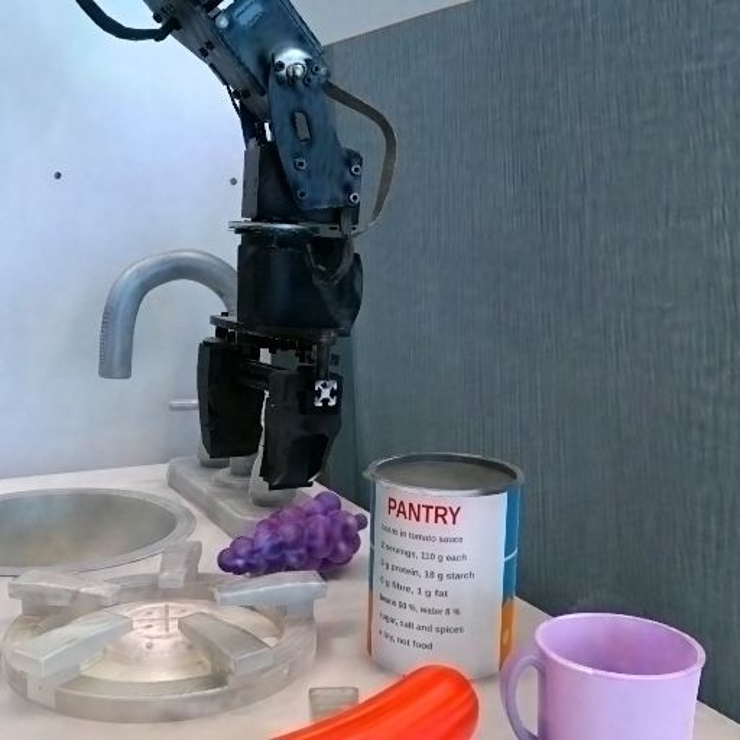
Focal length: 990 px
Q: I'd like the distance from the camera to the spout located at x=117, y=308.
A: Roughly 57 cm.
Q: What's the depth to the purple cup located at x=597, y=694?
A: Its depth is about 29 cm.
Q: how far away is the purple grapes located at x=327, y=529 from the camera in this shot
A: It's roughly 50 cm from the lens.
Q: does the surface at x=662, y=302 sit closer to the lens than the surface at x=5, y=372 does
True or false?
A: True.
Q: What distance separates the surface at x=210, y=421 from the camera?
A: It's 45 cm away.
